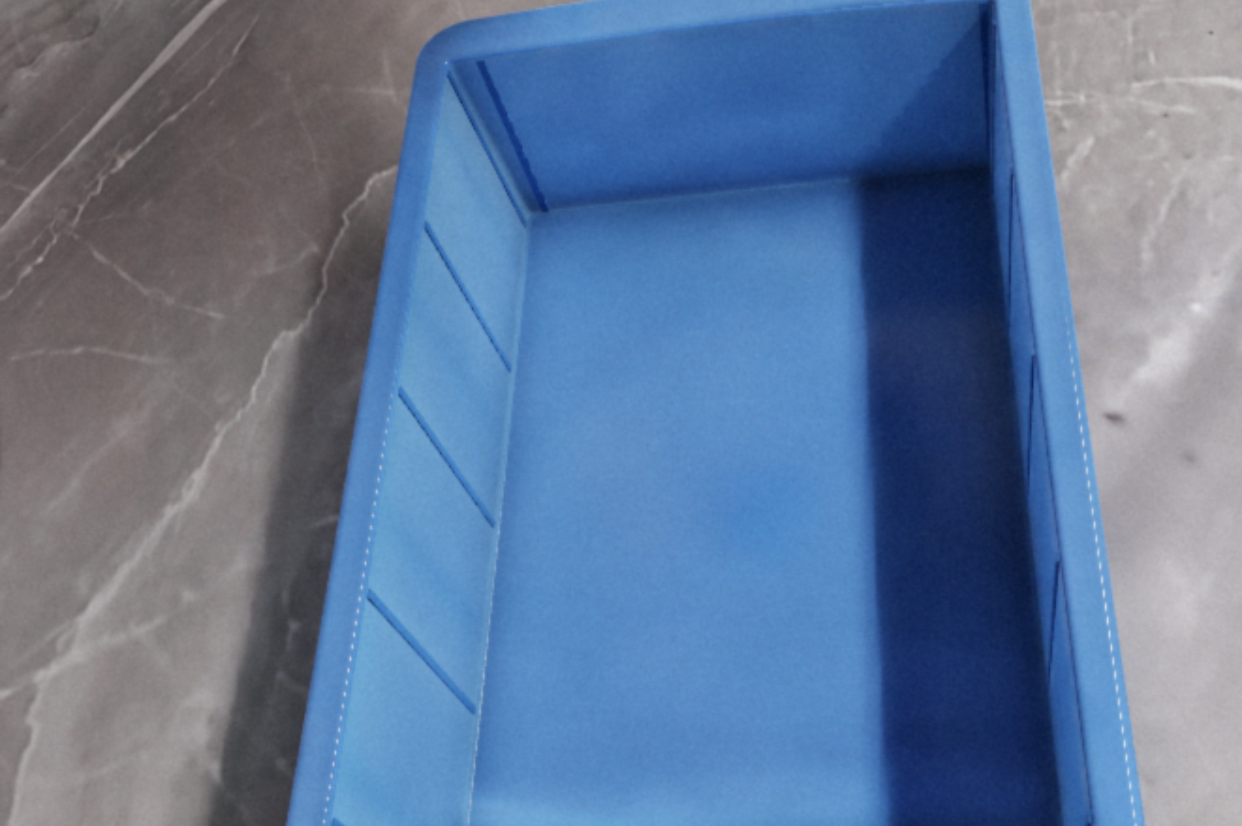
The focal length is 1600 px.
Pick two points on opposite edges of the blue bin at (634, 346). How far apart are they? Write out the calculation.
Physical span ≈ 13.1 cm
Opposite edges: (344, 485), (1093, 461)
Apparent span = √((1093 - 344)² + (485 - 461)²) = 749 px
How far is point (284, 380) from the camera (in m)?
0.383
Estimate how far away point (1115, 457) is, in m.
0.333
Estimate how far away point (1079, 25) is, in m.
0.404
